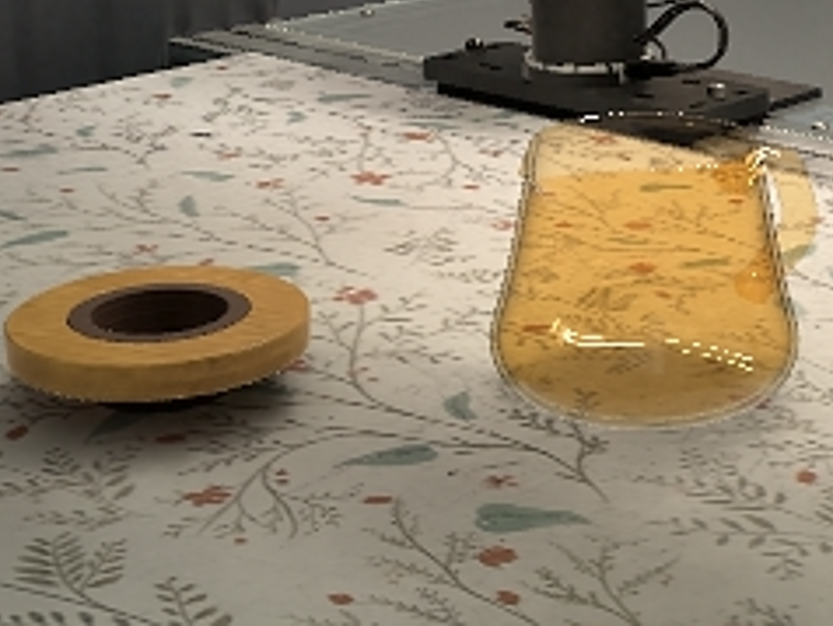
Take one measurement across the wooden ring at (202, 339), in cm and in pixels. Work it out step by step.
Actual size: about 9.8 cm
Opposite edges: (3, 339), (310, 339)
Size in the image = 310 - 3 = 307 px
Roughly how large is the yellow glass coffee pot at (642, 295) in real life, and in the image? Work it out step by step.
Actual size: about 9.1 cm
Opposite edges: (511, 251), (786, 292)
Size in the image = sqrt((786 - 511)^2 + (292 - 251)^2) = 278 px
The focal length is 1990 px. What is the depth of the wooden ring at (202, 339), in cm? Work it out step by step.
Distance = focal length * actual size / size in the image = 1990 * 9.8 / 307 = 63.5 cm
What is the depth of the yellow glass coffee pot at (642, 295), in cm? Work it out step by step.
Distance = focal length * actual size / size in the image = 1990 * 9.1 / 278 = 65.1 cm
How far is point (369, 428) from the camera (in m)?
0.644
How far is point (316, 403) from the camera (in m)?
0.664
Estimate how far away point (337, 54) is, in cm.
122.6
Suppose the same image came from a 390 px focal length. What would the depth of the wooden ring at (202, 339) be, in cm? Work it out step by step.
Distance = focal length * actual size / size in the image = 390 * 9.8 / 307 = 12.4 cm
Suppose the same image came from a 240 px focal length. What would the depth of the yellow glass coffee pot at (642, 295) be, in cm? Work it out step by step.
Distance = focal length * actual size / size in the image = 240 * 9.1 / 278 = 7.9 cm
